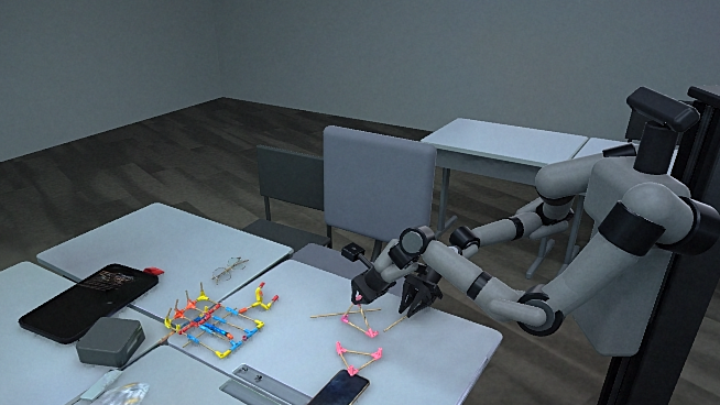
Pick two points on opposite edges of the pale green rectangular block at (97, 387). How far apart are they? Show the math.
Physical size ≈ 10.0 cm
Edge pixels: (84, 400), (118, 369)
Size in pixels = sqrt((118 - 84)^2 + (400 - 369)^2) = 46 px
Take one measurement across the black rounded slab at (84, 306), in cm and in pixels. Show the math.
Physical size ≈ 34.6 cm
Edge pixels: (39, 334), (143, 271)
Size in pixels = sqrt((143 - 39)^2 + (334 - 271)^2) = 122 px
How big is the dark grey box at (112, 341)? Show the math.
Physical size ≈ 13.7 cm
Edge pixels: (80, 338), (140, 345)
Size in pixels = sqrt((140 - 80)^2 + (345 - 338)^2) = 60 px
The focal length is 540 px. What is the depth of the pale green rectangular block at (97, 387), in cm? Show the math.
Depth = focal length * physical size / size in pixels = 540 * 10.0 / 46 = 117.4 cm
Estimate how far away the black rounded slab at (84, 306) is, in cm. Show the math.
Depth = focal length * physical size / size in pixels = 540 * 34.6 / 122 = 153.1 cm
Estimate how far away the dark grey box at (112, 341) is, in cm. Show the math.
Depth = focal length * physical size / size in pixels = 540 * 13.7 / 60 = 123.3 cm
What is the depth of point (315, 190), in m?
2.29
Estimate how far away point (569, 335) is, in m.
2.32
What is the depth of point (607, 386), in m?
1.38
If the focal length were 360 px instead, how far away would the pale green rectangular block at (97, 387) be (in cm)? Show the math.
Depth = focal length * physical size / size in pixels = 360 * 10.0 / 46 = 78.3 cm
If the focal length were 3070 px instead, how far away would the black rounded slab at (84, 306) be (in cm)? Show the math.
Depth = focal length * physical size / size in pixels = 3070 * 34.6 / 122 = 870.7 cm
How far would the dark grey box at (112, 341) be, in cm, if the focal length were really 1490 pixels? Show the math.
Depth = focal length * physical size / size in pixels = 1490 * 13.7 / 60 = 340.2 cm
